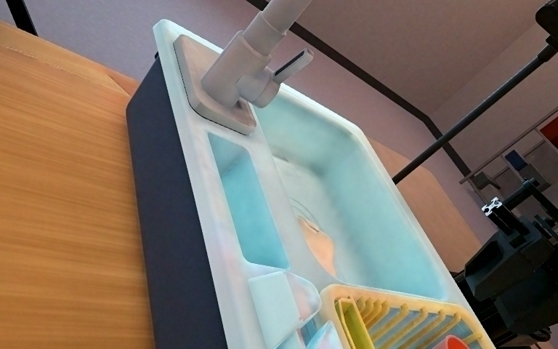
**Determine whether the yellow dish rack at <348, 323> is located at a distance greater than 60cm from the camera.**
no

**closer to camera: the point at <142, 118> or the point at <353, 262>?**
The point at <142, 118> is closer.

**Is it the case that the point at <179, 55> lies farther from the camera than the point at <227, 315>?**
yes

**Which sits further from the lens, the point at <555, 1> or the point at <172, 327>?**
The point at <555, 1> is the more distant one.

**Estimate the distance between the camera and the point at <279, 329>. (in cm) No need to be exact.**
It's roughly 19cm from the lens.

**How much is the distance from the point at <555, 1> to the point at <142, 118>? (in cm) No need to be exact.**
I'd say 50cm.

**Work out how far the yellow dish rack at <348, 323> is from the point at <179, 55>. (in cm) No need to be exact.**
21cm or so.

